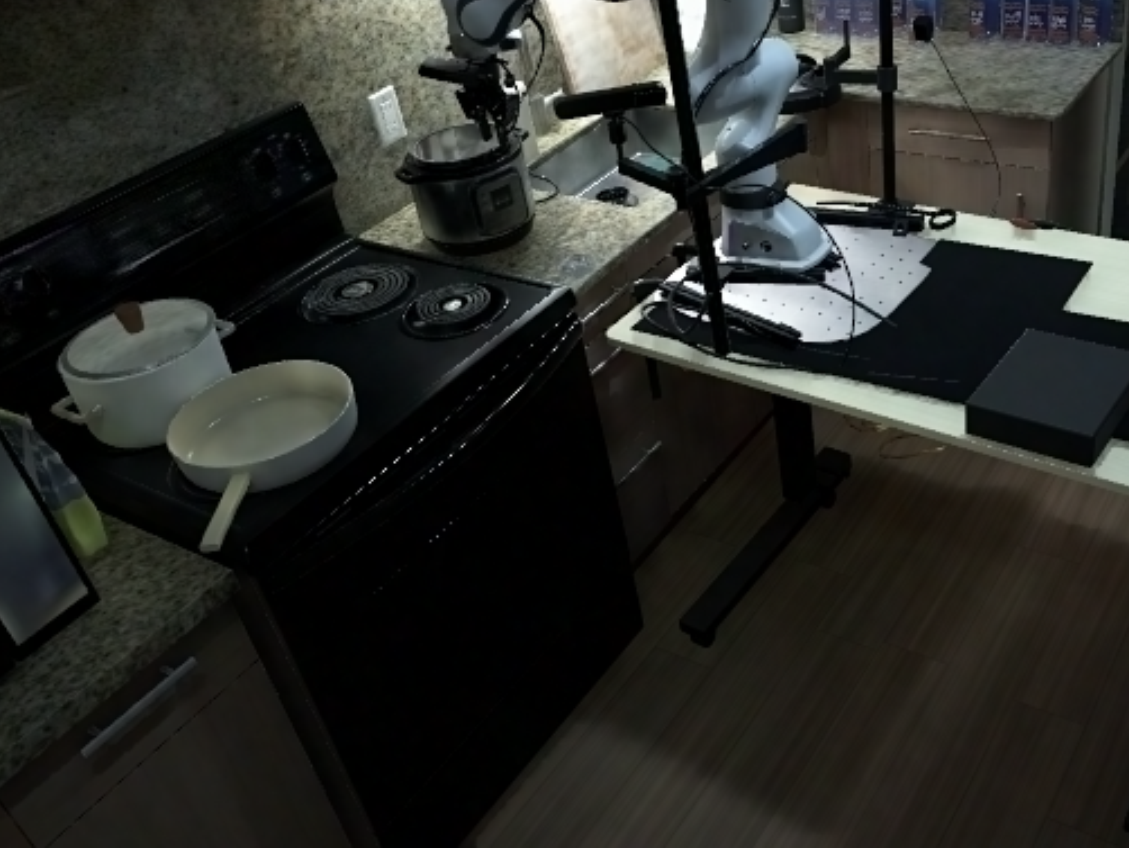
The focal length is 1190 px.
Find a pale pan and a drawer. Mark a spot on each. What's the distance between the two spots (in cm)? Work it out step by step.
Pale pan: pixel (277, 435), depth: about 182.8 cm
Drawer: pixel (918, 131), depth: about 285.6 cm
Difference in the image plane: about 136.1 cm
Depth difference = 285.6 - 182.8 = 102.8 cm
Distance = sqrt(difference in the image plane^2 + depth difference^2) = sqrt(136.1^2 + 102.8^2) = 170.6 cm
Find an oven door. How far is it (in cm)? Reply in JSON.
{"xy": [376, 592], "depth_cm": 187.1}
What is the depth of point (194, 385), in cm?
183.5
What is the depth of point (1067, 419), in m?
1.723
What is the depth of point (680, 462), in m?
2.785
